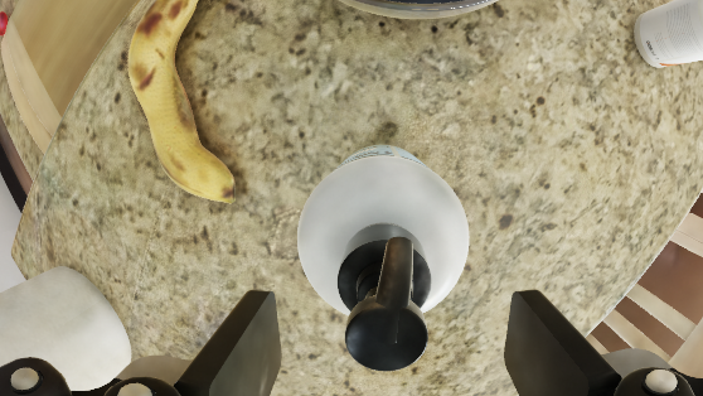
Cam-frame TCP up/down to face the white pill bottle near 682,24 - Up.
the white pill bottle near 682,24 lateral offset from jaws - 21.0 cm right.
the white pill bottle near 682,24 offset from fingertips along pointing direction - 10.5 cm.
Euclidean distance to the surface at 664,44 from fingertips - 27.7 cm.
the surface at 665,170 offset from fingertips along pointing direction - 16.8 cm.
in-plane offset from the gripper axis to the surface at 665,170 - 25.1 cm right / 1.7 cm up.
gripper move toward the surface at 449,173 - 4.4 cm right / 1.8 cm up / 16.6 cm forward.
